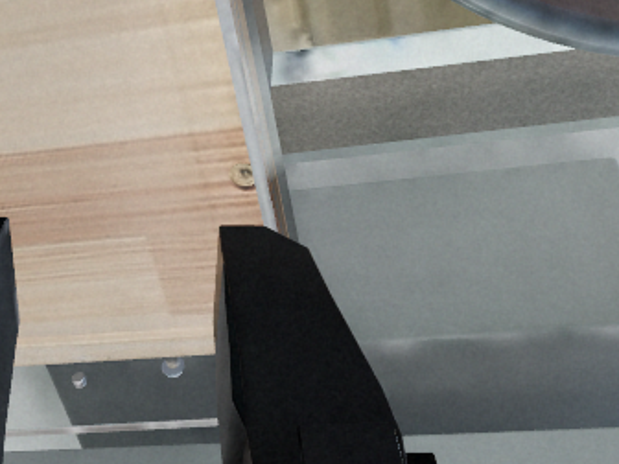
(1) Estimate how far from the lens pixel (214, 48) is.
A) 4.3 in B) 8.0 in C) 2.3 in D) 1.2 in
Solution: B
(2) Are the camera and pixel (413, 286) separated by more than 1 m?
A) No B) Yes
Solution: A
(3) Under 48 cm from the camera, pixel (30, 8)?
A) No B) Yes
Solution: B
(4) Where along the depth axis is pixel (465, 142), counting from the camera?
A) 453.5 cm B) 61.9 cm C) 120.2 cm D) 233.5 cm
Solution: B
